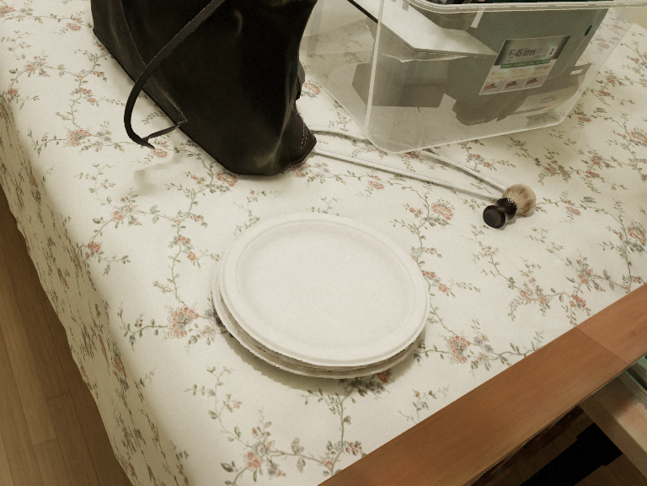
Prompt: Along the viewing direction, how far away is the paper plate at pixel column 357, row 299?
Response: 75.7cm.

Prompt: Need depth of the shaving brush at pixel column 512, row 196 from the camera.
Response: 97.9cm.

Prompt: Who's closer to the camera, the black handbag at pixel column 221, row 95 or the thin white curved rod at pixel column 372, row 165?
Response: The black handbag.

